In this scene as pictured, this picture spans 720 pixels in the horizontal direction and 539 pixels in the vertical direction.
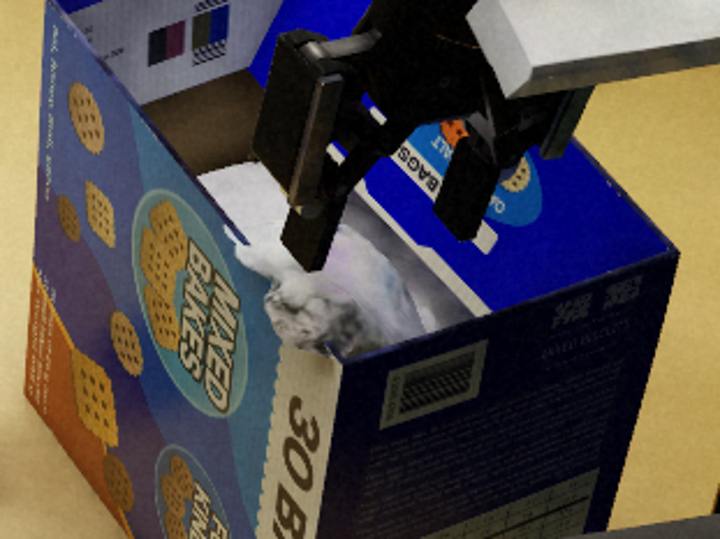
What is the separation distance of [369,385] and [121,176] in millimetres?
172

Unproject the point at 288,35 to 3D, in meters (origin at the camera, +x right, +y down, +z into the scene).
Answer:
(-0.026, -0.085, 1.281)

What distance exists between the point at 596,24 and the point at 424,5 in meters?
0.086

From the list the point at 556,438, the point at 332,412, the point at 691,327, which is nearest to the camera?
the point at 332,412

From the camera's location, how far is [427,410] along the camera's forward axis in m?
1.397

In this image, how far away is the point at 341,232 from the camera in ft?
4.701

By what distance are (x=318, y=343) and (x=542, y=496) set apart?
0.174 meters

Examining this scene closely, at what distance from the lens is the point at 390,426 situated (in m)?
1.391

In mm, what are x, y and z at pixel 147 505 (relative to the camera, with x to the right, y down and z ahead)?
(-94, 104, 1553)

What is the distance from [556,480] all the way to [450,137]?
0.152 metres

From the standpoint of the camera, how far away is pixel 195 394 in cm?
147.5

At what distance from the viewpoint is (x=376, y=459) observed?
1402 mm

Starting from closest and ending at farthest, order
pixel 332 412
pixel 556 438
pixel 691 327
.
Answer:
pixel 332 412 < pixel 556 438 < pixel 691 327

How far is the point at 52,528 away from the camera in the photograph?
1.580 meters

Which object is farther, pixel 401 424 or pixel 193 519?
pixel 193 519

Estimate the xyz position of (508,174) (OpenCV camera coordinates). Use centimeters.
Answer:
(5.8, -3.7, 137.9)

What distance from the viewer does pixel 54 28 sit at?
1492 mm

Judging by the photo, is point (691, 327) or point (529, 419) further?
point (691, 327)

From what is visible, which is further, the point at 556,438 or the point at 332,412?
the point at 556,438

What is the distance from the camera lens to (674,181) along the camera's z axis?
1.798m

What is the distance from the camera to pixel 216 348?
4.733 ft

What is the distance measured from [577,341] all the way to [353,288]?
96 millimetres

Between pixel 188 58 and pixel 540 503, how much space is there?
0.837 feet
